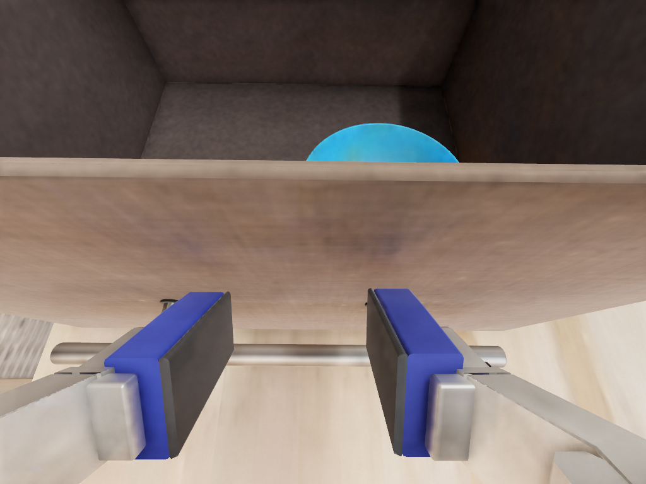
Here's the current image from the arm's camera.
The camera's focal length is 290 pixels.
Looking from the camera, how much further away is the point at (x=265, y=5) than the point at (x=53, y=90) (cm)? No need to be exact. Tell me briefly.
About 7 cm.
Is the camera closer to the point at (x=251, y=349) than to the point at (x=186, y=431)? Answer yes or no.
no
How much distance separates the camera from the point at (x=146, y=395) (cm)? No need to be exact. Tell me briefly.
It's roughly 5 cm from the lens.
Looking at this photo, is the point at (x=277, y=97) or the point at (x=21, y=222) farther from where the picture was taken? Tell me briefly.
That's the point at (x=277, y=97).
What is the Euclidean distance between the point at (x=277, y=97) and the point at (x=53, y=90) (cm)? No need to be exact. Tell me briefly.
Roughly 20 cm in a straight line.
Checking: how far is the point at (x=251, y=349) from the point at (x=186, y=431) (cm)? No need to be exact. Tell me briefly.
That's roughly 7 cm.
